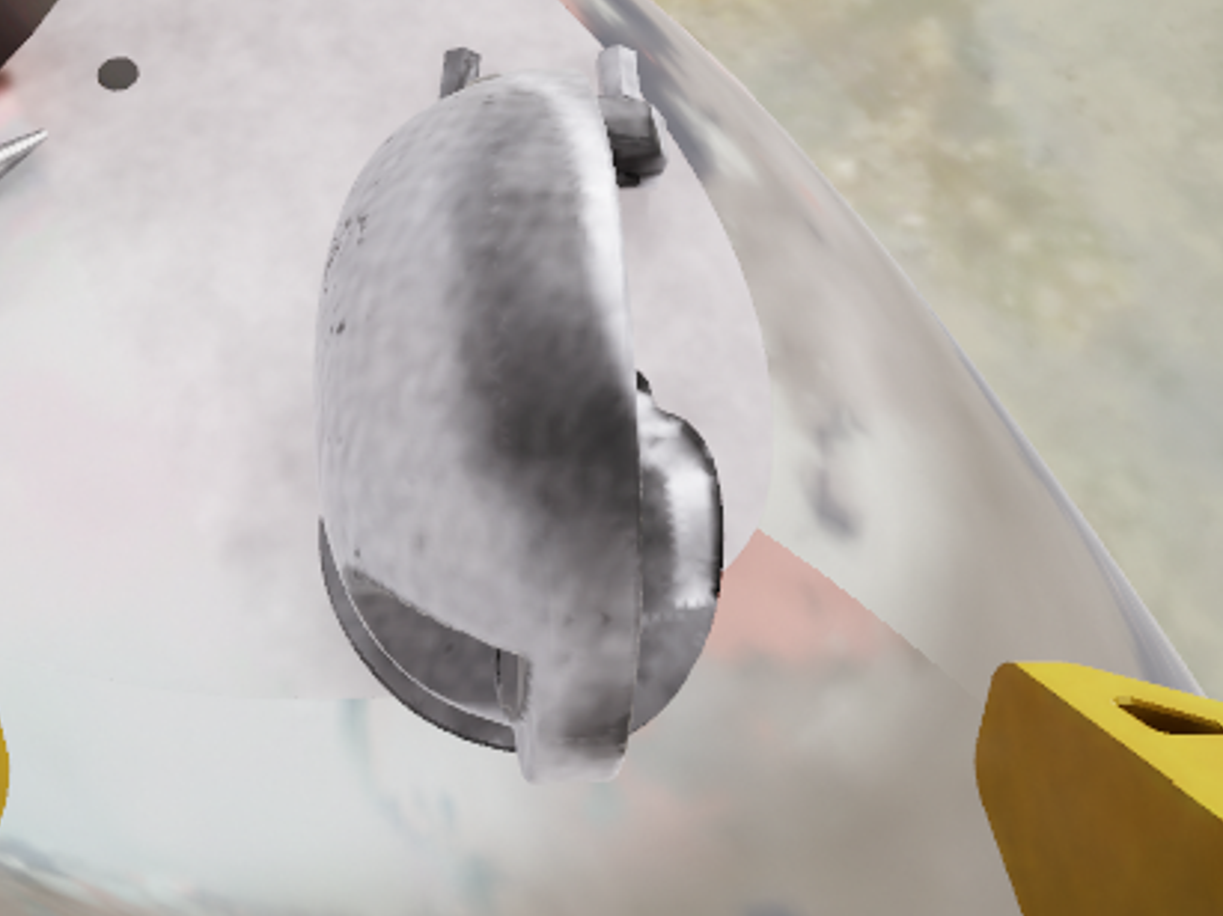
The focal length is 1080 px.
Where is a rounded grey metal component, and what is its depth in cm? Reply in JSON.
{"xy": [444, 337], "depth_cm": 13.1}
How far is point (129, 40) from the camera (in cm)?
22.1
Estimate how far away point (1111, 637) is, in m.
0.223
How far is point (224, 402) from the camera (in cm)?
18.9
